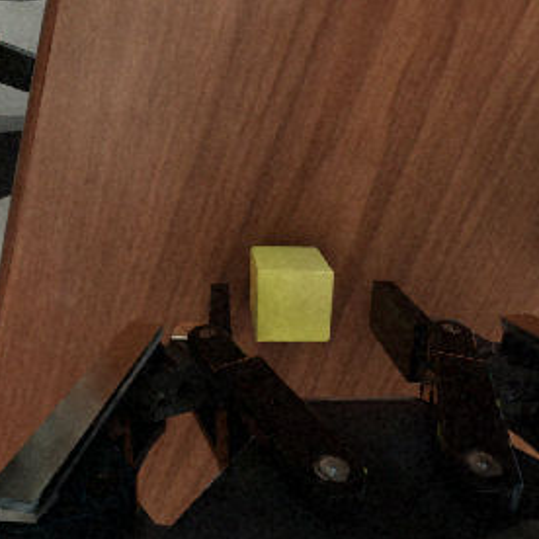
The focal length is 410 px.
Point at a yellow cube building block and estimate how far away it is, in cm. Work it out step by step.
Pixel: (295, 307)
Opposite edges: (291, 246), (291, 341)
Size in pixels = 341 − 246 = 95 px
Real size ≈ 3.9 cm
Depth = focal length × real size / size in pixels = 410 × 3.9 / 95 = 16.8 cm
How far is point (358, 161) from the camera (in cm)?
16.9
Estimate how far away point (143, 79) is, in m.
0.159
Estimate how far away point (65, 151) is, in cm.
16.6
